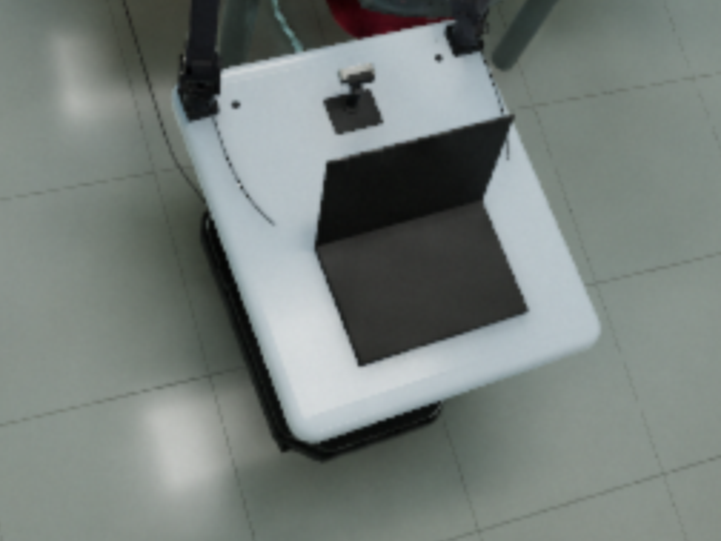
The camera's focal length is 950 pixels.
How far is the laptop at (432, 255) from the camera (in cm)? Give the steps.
Real size ≈ 40.8 cm
Opposite edges: (403, 140), (454, 337)
Size in pixels = √((454 − 403)² + (337 − 140)²) = 203 px
Distance = focal length × real size ÷ size in pixels = 950 × 40.8 ÷ 203 = 190.9 cm
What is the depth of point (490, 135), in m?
1.787
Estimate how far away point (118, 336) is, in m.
2.522
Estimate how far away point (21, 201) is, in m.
2.552
